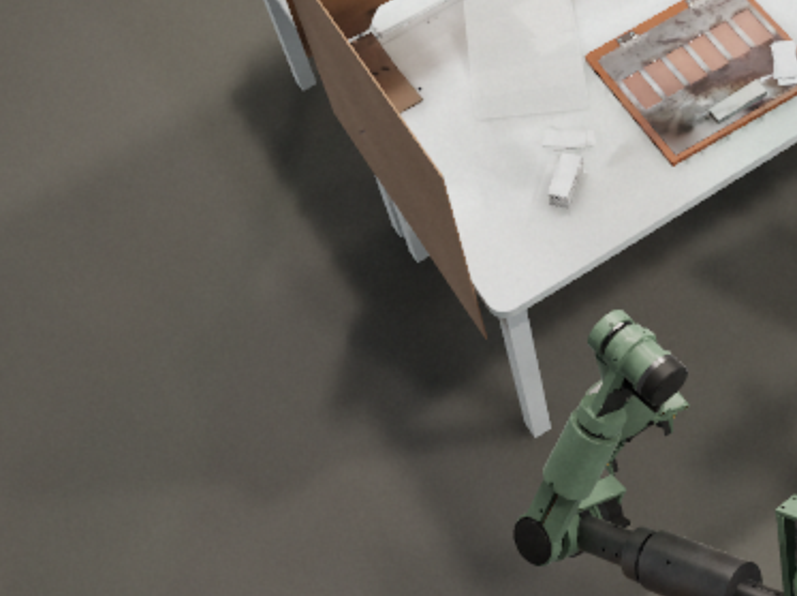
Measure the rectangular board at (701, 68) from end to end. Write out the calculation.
Physical size ≈ 30.7 cm
Edge pixels: (628, 111), (777, 25)
Size in the image = √((777 - 628)² + (111 - 25)²) = 172 px
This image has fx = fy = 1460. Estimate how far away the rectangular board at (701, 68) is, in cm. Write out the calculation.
Distance from the camera = focal length × physical size / size in the image = 1460 × 30.7 / 172 = 260.6 cm
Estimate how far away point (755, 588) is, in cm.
161.9
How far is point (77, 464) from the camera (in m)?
3.272
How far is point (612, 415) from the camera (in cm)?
167.8
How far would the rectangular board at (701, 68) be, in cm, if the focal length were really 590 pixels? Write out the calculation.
Distance from the camera = focal length × physical size / size in the image = 590 × 30.7 / 172 = 105.3 cm
